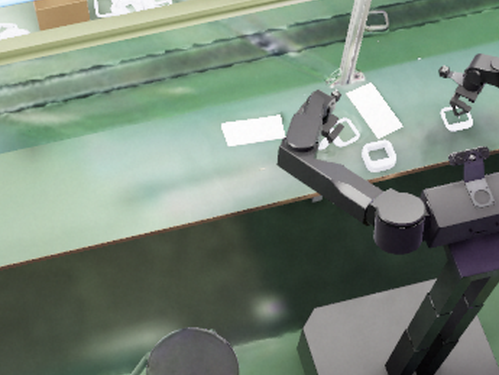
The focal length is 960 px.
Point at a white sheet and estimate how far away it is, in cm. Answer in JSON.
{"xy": [243, 135], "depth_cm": 304.1}
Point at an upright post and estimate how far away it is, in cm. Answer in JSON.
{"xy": [355, 32], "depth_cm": 287.7}
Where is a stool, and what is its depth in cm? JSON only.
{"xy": [190, 364], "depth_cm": 307.3}
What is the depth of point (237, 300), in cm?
365.9
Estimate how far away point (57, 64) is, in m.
3.163
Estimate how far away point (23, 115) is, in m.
3.085
